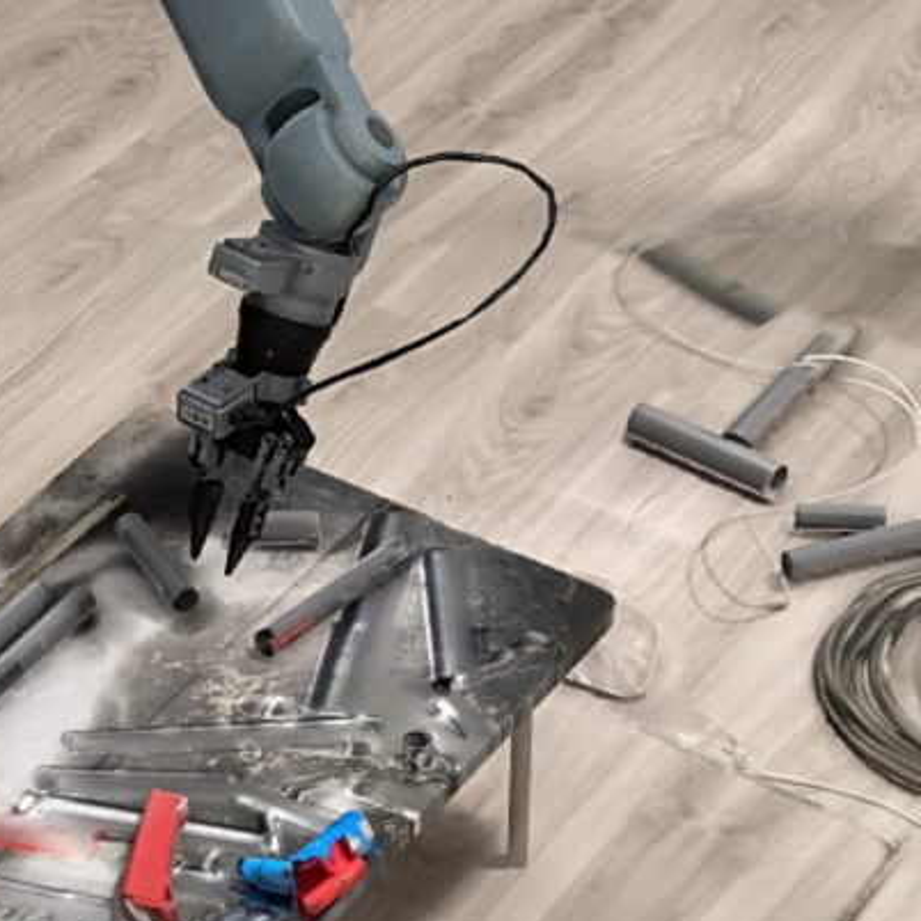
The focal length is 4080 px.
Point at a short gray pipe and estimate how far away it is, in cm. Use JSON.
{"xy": [851, 514], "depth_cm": 347.9}
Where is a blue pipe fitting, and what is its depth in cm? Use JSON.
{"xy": [337, 874], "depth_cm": 278.1}
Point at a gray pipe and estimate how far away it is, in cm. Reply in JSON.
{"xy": [319, 610], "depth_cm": 300.3}
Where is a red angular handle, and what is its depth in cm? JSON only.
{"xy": [154, 906], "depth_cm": 275.9}
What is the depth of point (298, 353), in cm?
290.5
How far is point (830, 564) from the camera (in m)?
3.439
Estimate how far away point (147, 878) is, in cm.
277.9
